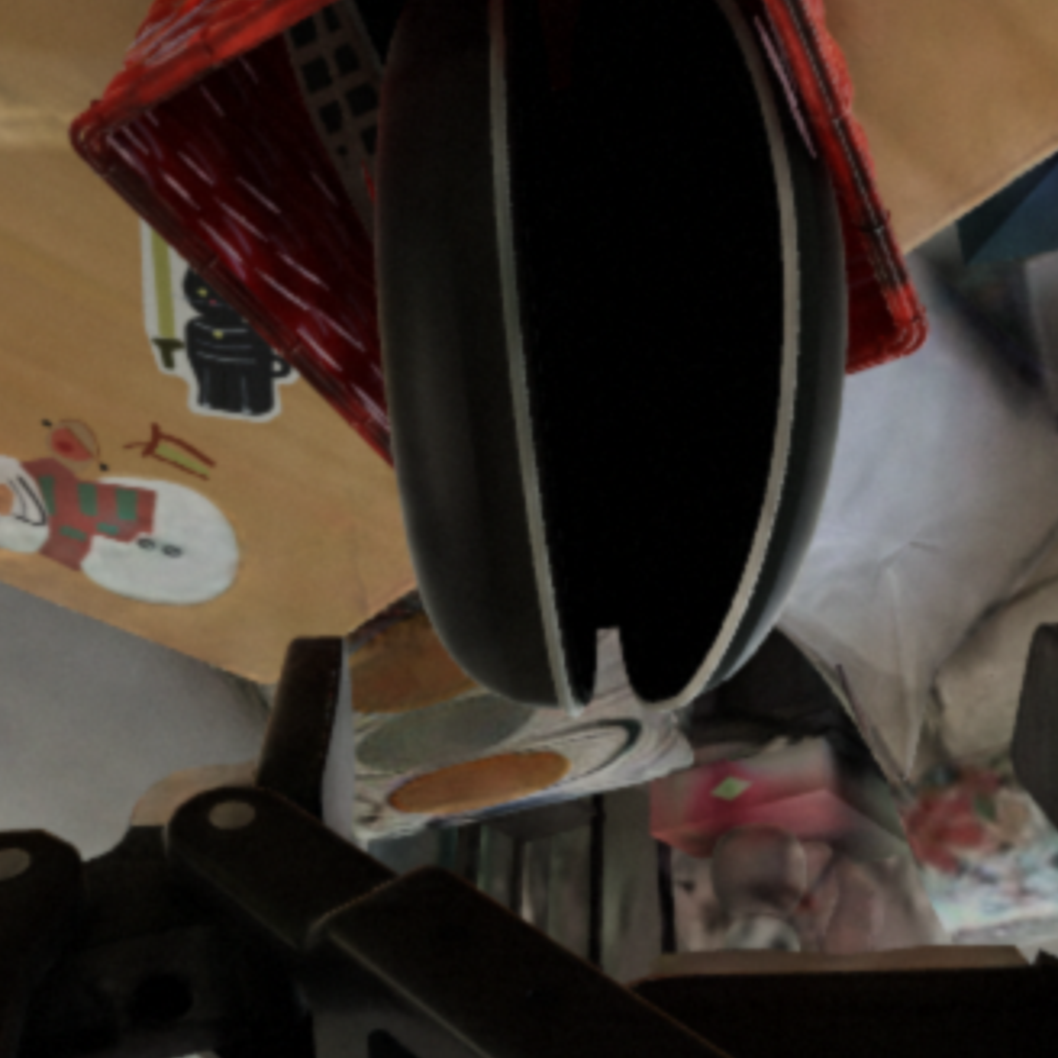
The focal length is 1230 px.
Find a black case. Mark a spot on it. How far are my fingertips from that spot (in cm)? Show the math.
Where the fingertips would meet: at (668, 653), depth ≈ 16.8 cm
Black case: at (659, 472), depth ≈ 26.0 cm
Forward = object depth - fingertip depth = 26.0 - 16.8 = 9.2 cm
Right of the fingertips ≈ 1.3 cm
Down from the fingertips ≈ -3.9 cm
Straight-line distance = √(forward² + right² + down²) = √(9.2² + 1.3² + (-3.9)²) = 10.1 cm
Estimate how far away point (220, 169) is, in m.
0.27
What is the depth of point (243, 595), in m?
0.54
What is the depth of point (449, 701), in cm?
140.9
